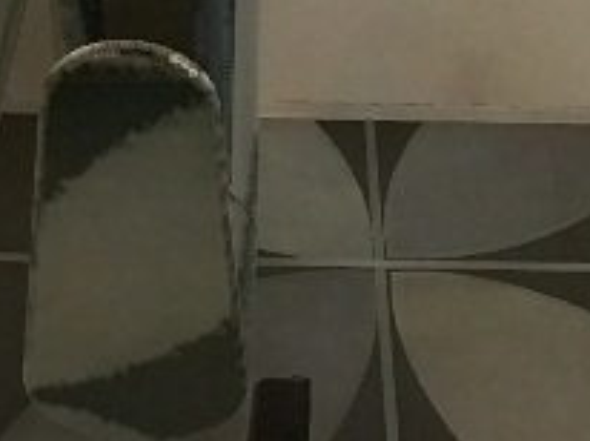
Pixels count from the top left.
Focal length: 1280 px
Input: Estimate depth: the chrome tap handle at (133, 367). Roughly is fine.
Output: 10 inches
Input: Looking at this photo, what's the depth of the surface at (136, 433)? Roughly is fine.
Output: 11 inches
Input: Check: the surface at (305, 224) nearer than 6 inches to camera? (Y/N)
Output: N
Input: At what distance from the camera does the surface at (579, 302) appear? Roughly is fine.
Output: 14 inches
